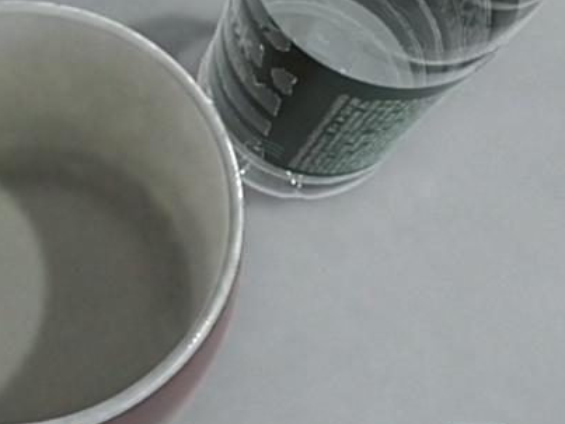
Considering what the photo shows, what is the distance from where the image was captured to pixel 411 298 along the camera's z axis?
0.24 meters

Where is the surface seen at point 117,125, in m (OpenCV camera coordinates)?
(-0.041, -0.022, 0.195)

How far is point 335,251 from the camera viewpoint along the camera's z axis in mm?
237

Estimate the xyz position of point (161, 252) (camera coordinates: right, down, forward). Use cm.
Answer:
(-3.3, 1.1, 21.7)

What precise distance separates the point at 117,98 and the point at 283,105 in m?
0.04

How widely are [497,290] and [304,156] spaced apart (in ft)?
0.27

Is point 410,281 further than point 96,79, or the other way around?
point 410,281

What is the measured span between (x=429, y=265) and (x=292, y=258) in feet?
0.14

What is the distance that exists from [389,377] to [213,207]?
0.08m

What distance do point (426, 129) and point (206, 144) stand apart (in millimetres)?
120

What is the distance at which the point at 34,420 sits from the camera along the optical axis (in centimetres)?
19.7

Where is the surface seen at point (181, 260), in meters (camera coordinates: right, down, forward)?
(-0.027, 0.013, 0.214)

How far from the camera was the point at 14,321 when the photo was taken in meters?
0.20

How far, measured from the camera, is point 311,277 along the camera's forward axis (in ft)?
0.76

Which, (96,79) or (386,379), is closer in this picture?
(96,79)

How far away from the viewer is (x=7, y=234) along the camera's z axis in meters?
0.21

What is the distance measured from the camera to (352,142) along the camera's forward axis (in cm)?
19.0

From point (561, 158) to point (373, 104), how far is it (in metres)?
0.12

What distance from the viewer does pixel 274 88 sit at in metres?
0.18

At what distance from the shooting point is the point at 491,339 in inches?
9.48
